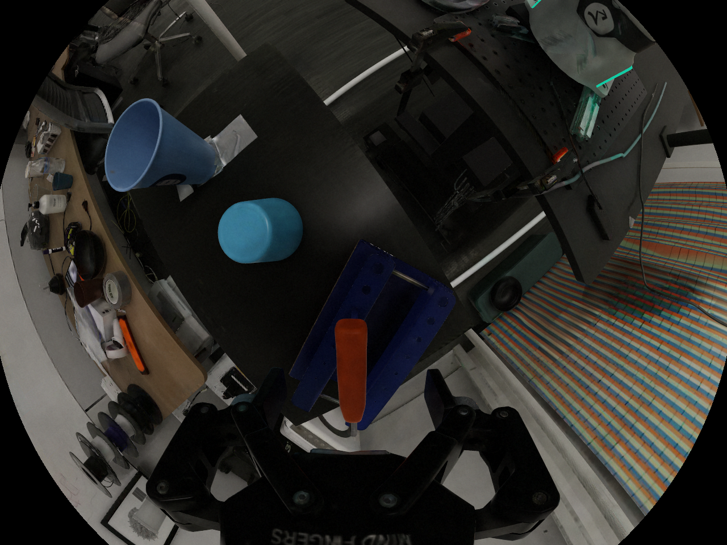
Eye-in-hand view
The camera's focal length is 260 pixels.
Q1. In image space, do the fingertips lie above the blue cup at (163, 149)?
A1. no

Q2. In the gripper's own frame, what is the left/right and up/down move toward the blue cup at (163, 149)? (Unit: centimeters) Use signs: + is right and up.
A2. (-16.9, 16.7)

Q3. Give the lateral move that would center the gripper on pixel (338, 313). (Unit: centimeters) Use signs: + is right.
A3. -1.7

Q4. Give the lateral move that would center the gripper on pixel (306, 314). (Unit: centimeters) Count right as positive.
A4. -6.7

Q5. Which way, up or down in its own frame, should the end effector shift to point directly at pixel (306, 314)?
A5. down

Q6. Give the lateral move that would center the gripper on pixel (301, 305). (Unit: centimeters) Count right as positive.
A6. -7.2

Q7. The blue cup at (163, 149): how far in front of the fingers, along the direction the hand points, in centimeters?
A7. 3.5

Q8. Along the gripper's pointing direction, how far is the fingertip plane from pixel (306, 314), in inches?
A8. 6.3

